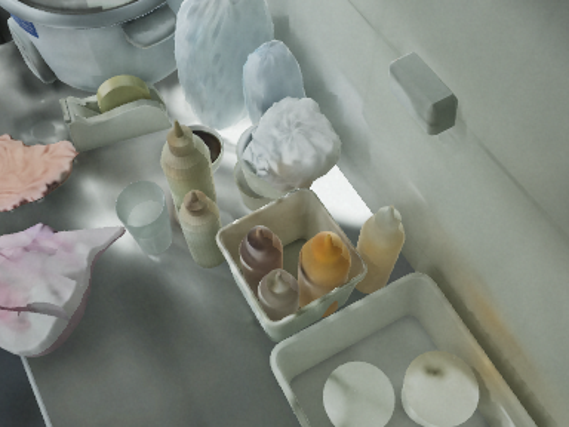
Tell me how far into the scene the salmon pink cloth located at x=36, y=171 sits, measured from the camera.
1068 mm.
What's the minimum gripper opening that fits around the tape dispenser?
119 mm.
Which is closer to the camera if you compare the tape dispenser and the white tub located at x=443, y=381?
The white tub.
